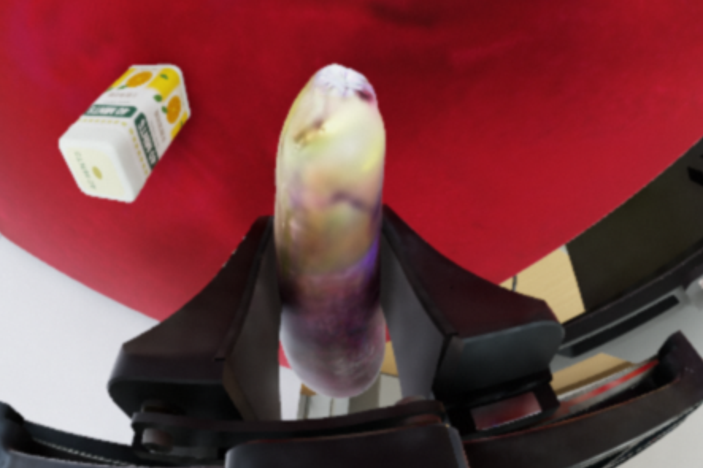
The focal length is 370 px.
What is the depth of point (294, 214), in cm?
8.8
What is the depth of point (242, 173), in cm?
26.4
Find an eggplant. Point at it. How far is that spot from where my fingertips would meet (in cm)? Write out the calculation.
Where the fingertips would meet: at (324, 232), depth ≈ 12.0 cm
Eggplant: at (348, 318), depth ≈ 10.2 cm
Ahead = object depth − fingertip depth = 10.2 − 12.0 = -1.8 cm
Right of the fingertips ≈ 0.8 cm
Down from the fingertips ≈ 2.3 cm
Straight-line distance = √(ahead² + right² + down²) = √((-1.8)² + 0.8² + 2.3²) = 3.0 cm
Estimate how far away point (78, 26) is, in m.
0.183
